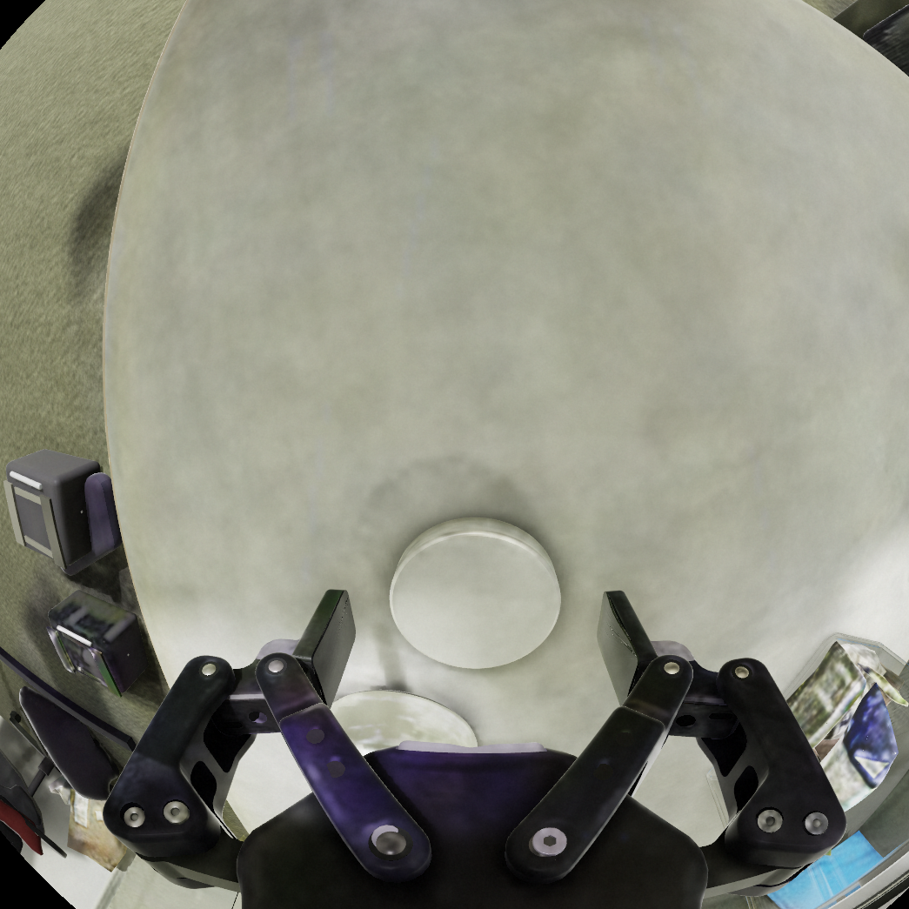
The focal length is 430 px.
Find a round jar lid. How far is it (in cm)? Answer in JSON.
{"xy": [503, 598], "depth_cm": 14.7}
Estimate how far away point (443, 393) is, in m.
0.144
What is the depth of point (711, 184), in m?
0.124
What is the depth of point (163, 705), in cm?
6.6
